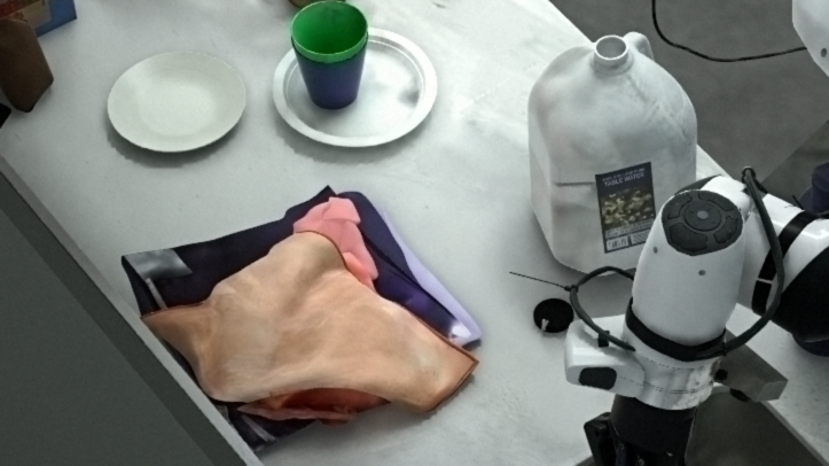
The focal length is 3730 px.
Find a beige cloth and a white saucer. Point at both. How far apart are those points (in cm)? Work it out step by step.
Beige cloth: at (315, 316), depth ≈ 355.9 cm
White saucer: at (162, 114), depth ≈ 385.7 cm
Gap in the image plane ≈ 25.9 cm
Depth gap = 385.7 - 355.9 = 29.8 cm
Total distance = sqrt(gap in the image plane^2 + depth gap^2) = sqrt(25.9^2 + 29.8^2) = 39.5 cm
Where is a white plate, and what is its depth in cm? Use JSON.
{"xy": [386, 69], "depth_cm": 390.1}
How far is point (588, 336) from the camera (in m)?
3.173
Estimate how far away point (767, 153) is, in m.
5.009
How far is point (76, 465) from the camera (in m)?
3.820
